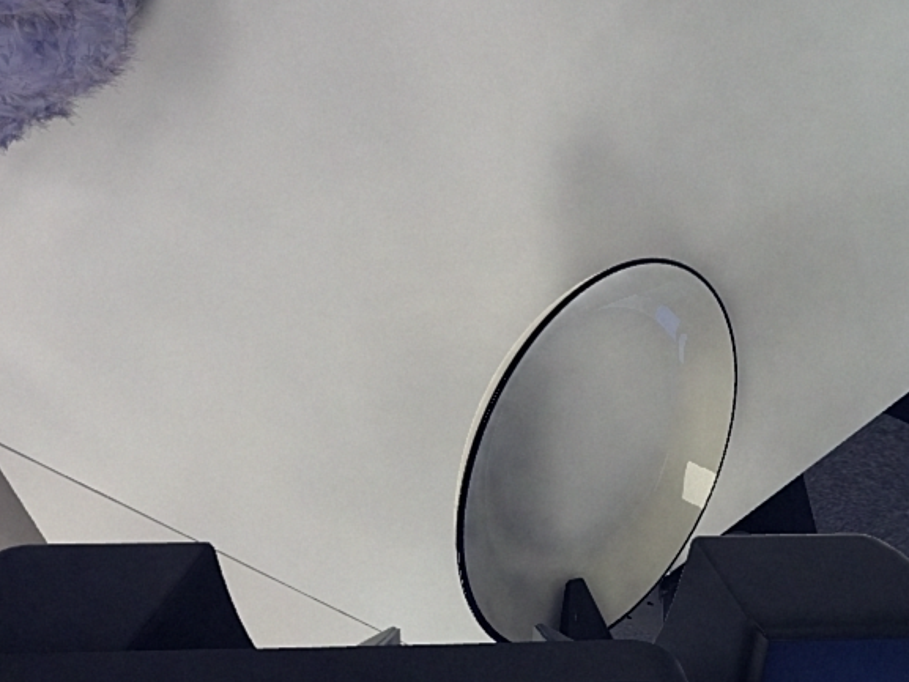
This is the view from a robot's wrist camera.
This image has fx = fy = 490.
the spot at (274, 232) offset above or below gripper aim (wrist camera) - Up 8 centimetres.
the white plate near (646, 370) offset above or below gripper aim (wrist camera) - Up 2 centimetres.
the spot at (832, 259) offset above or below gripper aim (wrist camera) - Up 9 centimetres.
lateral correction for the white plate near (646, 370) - Right.
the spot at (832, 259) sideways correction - Right 17 centimetres.
